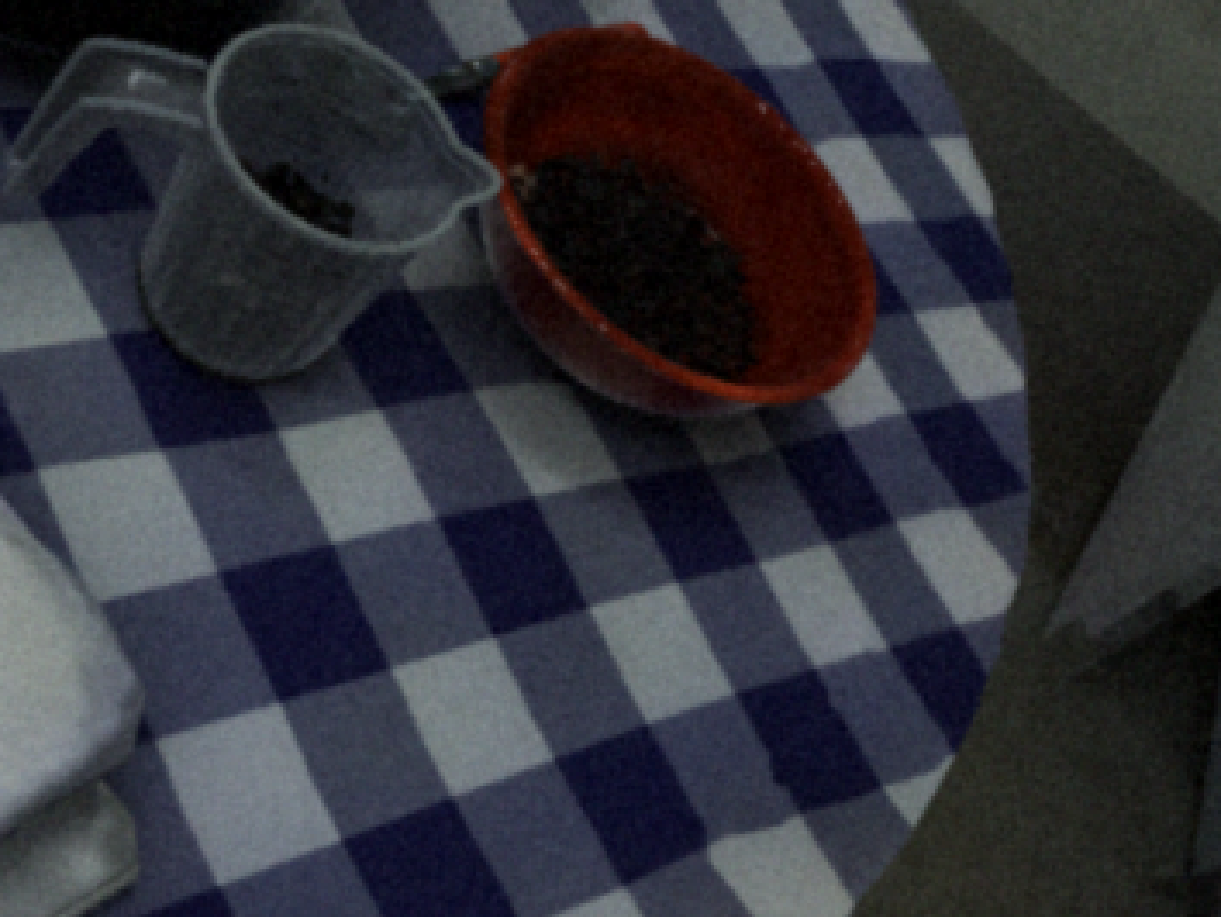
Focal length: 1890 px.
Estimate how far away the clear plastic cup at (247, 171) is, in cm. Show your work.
Real span ≈ 10.6 cm
Opposite edges: (102, 38), (379, 292)
Span in the image = √((379 - 102)² + (292 - 38)²) = 376 px
Distance from the camera = focal length × real span / span in the image = 1890 × 10.6 / 376 = 53.3 cm
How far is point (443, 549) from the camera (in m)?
0.610
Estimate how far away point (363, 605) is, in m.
0.583
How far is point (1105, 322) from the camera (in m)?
2.299
